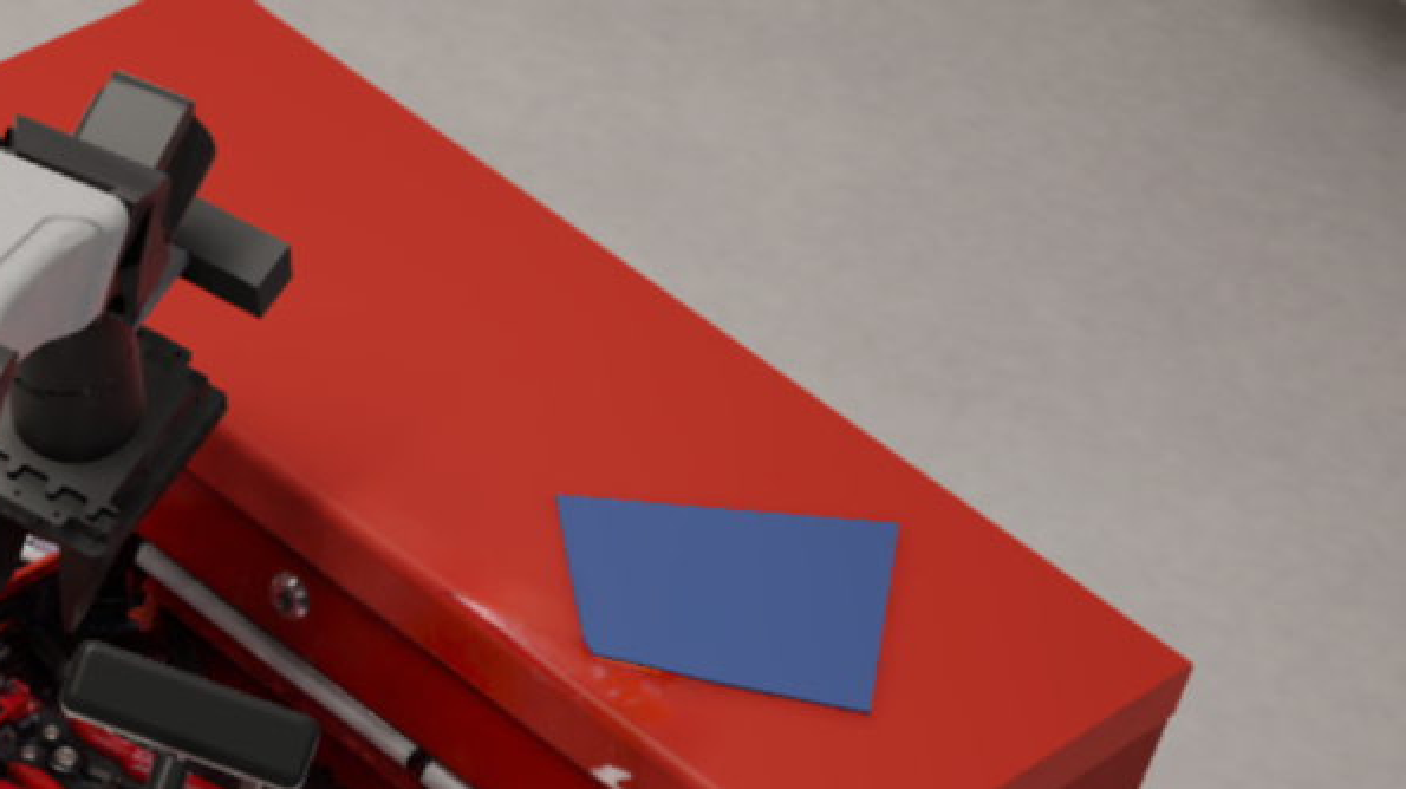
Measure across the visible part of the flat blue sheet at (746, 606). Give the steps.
Physical size ≈ 14.2 cm
Opposite edges: (572, 591), (883, 618)
Apparent size = √((883 − 572)² + (618 − 591)²) = 312 px
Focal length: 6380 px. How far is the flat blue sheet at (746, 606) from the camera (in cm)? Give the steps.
Depth = focal length × physical size ÷ apparent size = 6380 × 14.2 ÷ 312 = 290.4 cm
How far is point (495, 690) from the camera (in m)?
2.740
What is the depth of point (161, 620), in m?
2.915
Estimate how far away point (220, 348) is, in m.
2.837
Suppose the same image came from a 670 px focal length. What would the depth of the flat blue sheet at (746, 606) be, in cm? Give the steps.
Depth = focal length × physical size ÷ apparent size = 670 × 14.2 ÷ 312 = 30.5 cm
